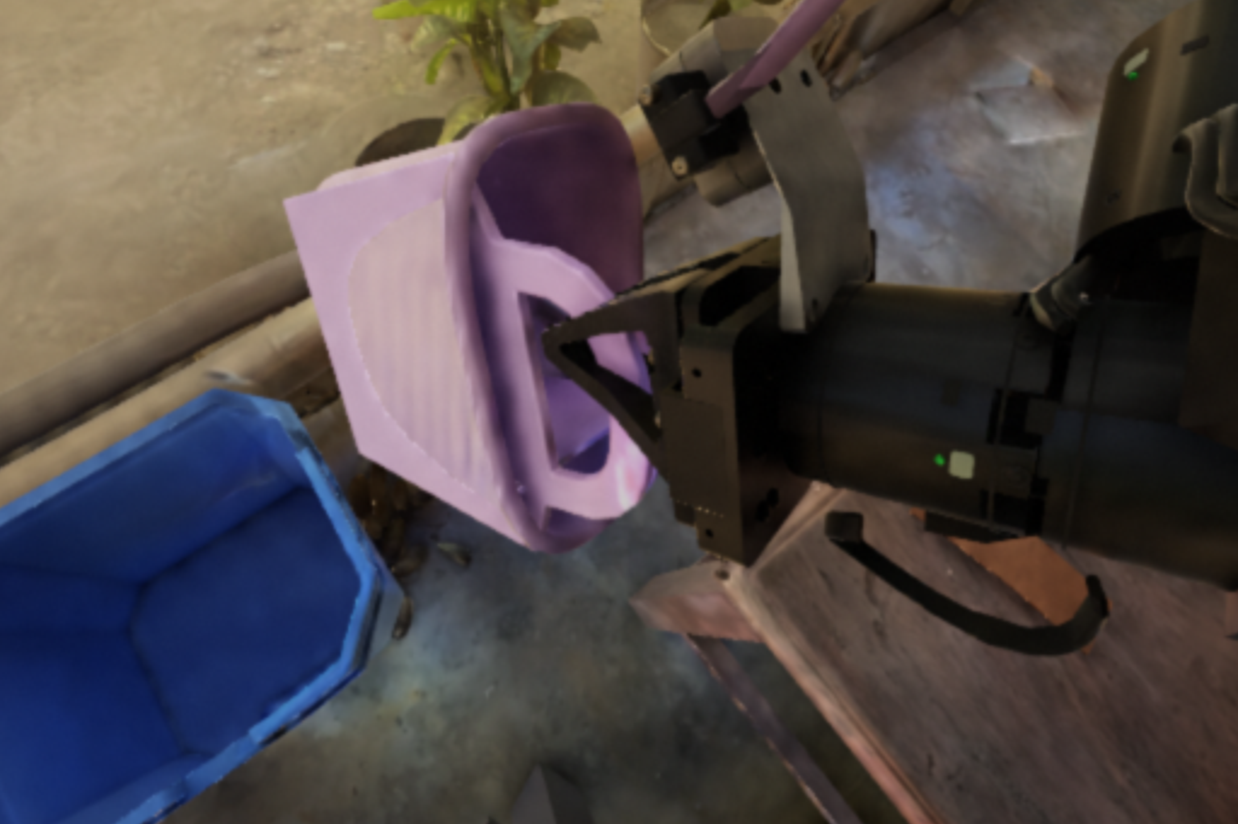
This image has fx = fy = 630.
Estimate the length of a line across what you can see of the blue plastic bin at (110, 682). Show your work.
Real size ≈ 28.3 cm
Edge pixels: (35, 488), (211, 785)
Size in pixels = √((211 − 35)² + (785 − 488)²) = 345 px
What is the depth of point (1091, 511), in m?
0.124
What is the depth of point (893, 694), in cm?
34.2
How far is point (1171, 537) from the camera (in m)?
0.118
